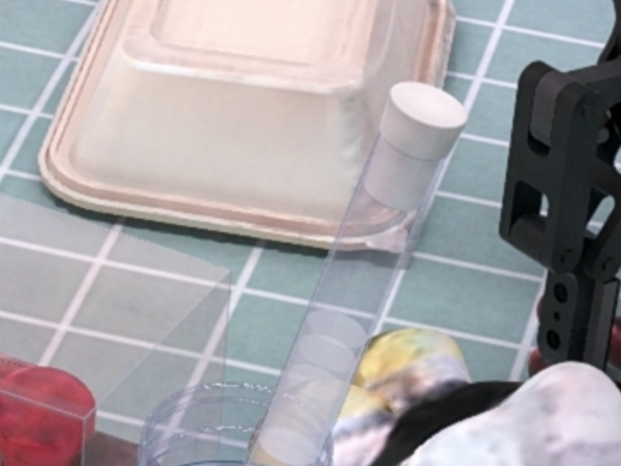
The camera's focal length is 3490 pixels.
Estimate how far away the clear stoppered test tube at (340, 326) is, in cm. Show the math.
Actual size ~ 1.9 cm
Opposite edges: (304, 312), (371, 339)
Size in the image = sqrt((371 - 304)**2 + (339 - 312)**2) = 72 px
Distance = focal length * actual size / size in the image = 3490 * 1.9 / 72 = 92.1 cm
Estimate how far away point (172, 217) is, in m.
1.177
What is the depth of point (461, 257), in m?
1.181
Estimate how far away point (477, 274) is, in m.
1.173
